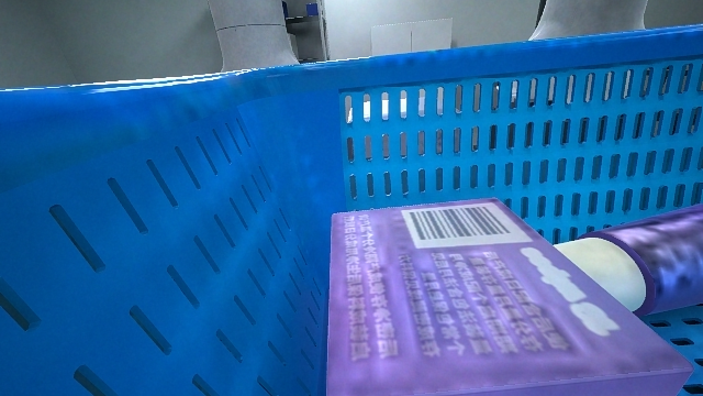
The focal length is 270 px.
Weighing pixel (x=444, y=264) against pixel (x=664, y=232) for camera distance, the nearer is pixel (x=444, y=264).
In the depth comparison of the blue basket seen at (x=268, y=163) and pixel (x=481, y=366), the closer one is pixel (x=481, y=366).
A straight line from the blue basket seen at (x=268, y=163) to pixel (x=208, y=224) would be 4.4 centimeters long.
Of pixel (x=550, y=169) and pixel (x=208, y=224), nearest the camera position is pixel (x=208, y=224).
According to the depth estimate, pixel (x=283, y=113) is 10.9 centimeters from the camera.
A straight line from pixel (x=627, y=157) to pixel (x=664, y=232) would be 3.9 centimeters long.
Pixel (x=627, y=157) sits 12.2 centimeters from the camera.
